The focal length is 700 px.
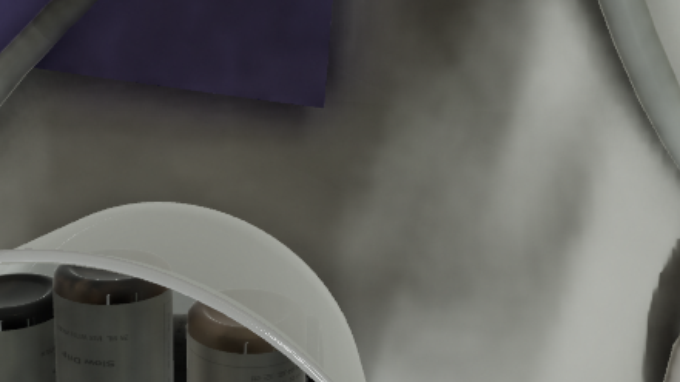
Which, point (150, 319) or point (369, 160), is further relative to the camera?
point (369, 160)

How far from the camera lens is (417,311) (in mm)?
176

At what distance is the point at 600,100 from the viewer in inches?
6.41

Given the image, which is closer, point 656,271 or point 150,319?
point 150,319

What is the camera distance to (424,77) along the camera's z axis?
163 millimetres

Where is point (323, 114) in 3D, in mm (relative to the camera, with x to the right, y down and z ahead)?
(-4, -18, 165)

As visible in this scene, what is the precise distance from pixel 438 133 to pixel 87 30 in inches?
3.31

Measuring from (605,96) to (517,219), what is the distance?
33mm

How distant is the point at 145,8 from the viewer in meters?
0.152

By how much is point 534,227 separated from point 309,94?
6.1cm

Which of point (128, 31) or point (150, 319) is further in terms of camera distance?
point (128, 31)

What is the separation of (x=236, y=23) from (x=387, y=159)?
47 mm

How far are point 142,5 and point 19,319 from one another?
0.073m

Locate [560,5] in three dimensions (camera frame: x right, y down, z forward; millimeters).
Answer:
(47, -40, 158)

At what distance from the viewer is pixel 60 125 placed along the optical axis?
0.168m

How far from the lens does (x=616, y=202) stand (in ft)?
0.550

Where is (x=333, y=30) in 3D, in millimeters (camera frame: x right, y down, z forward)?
(-2, -37, 161)

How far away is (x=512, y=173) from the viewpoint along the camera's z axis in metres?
0.167

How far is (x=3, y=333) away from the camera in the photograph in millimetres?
129

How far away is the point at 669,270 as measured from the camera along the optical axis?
17.1cm
